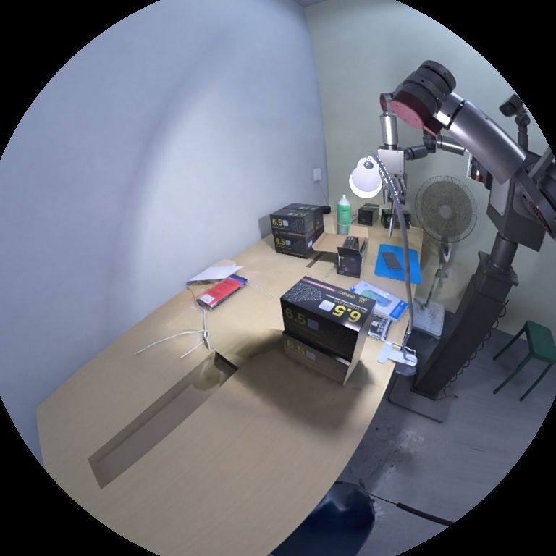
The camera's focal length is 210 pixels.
Along the viewing direction, how far away is the standing fan seen at (451, 216)? Measure in millimetres. Number only. Answer: 855
Is pixel (413, 232) nearer to the point the photo was taken from than pixel (64, 179)? Answer yes or no. Answer: No
Estimate depth: the black box seen at (347, 318). Measure in millimetres. Number only. Answer: 348
Depth ordering question: pixel (103, 268) in front of pixel (350, 318) relative to the camera? Answer yes or no. Answer: No
what depth is pixel (181, 127) at
Measure in millimetres. Number only. Answer: 596
